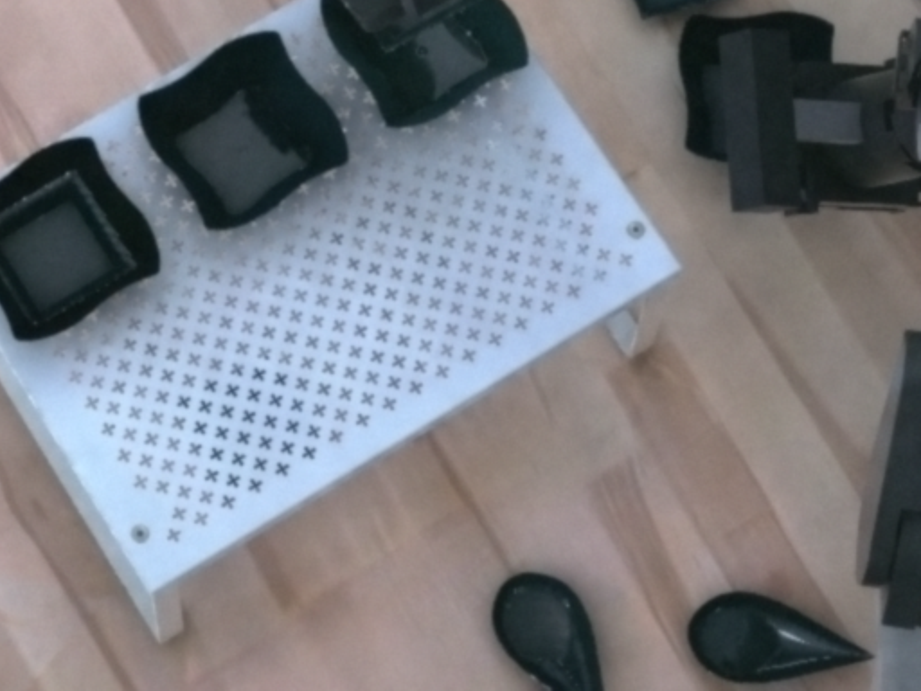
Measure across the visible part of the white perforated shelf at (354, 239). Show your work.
Real size ≈ 32.6 cm
Opposite edges: (33, 435), (572, 108)
Apparent size = √((572 − 33)² + (435 − 108)²) = 630 px
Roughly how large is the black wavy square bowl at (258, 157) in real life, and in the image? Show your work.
Real size ≈ 8.4 cm
Opposite edges: (172, 174), (310, 86)
Apparent size = √((310 − 172)² + (174 − 86)²) = 164 px
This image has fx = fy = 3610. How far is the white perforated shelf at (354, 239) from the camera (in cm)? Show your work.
Depth = focal length × real size ÷ apparent size = 3610 × 32.6 ÷ 630 = 186.8 cm
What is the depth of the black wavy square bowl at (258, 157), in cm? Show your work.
Depth = focal length × real size ÷ apparent size = 3610 × 8.4 ÷ 164 = 184.9 cm
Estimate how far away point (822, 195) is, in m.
1.864
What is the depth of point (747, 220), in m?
2.015
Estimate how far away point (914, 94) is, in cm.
177.9
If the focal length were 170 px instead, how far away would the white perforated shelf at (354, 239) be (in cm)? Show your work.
Depth = focal length × real size ÷ apparent size = 170 × 32.6 ÷ 630 = 8.8 cm
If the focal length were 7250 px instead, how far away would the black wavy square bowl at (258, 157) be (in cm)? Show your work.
Depth = focal length × real size ÷ apparent size = 7250 × 8.4 ÷ 164 = 371.3 cm
